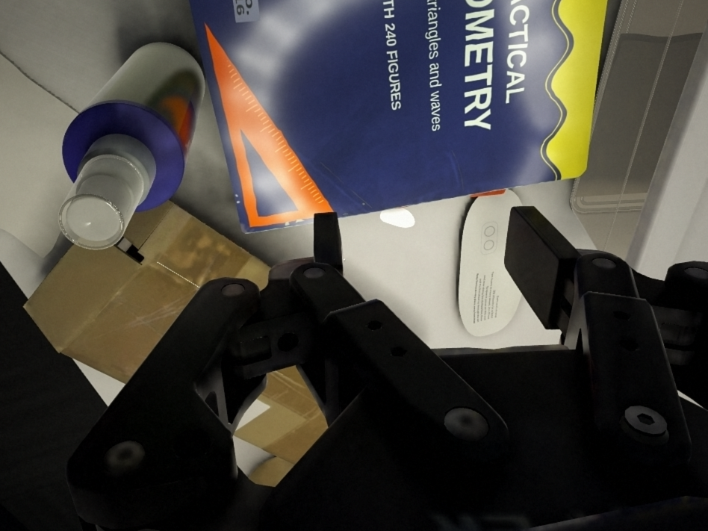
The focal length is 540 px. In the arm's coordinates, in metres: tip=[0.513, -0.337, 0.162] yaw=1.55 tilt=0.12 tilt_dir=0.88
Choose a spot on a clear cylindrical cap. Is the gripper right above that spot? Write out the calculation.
Clear cylindrical cap: at (107, 185)
Going straight down, the gripper lands at: (340, 90)
Error right in the image ≈ -0.103 m
Error up in the image ≈ 0.010 m (as if seen from straight overhead; perspective puts the point's pixel below the landing spot)
Image right, in the arm's axes = (cos(yaw), sin(yaw)) = (cos(1.55), sin(1.55)) = (0.021, 1.000)
Image up, in the arm's axes = (-sin(yaw), cos(yaw)) = (-1.000, 0.021)
Move = error right × image right + error up × image up = -0.103 × (0.021, 1.000) + 0.010 × (-1.000, 0.021) = (-0.012, -0.103) m
Target = tip + move = (0.513, -0.337) + (-0.012, -0.103) = (0.501, -0.440) m
Length of the move = √((-0.012)² + (-0.103)²) = 0.104 m
Lined up (within 0.02 m)? 0.104 ≥ 0.02, so no
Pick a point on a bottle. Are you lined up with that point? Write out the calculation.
Bottle: at (168, 107)
Going straight down, the gripper lands at: (340, 90)
Error right in the image ≈ -0.089 m
Error up in the image ≈ 0.017 m (as if seen from straight overhead; perspective puts the point's pixel below the landing spot)
Image right, in the arm's axes = (cos(yaw), sin(yaw)) = (cos(1.55), sin(1.55)) = (0.021, 1.000)
Image up, in the arm's axes = (-sin(yaw), cos(yaw)) = (-1.000, 0.021)
Move = error right × image right + error up × image up = -0.089 × (0.021, 1.000) + 0.017 × (-1.000, 0.021) = (-0.019, -0.089) m
Target = tip + move = (0.513, -0.337) + (-0.019, -0.089) = (0.494, -0.426) m
Length of the move = √((-0.019)² + (-0.089)²) = 0.091 m
Lined up (within 0.02 m)? 0.091 ≥ 0.02, so no
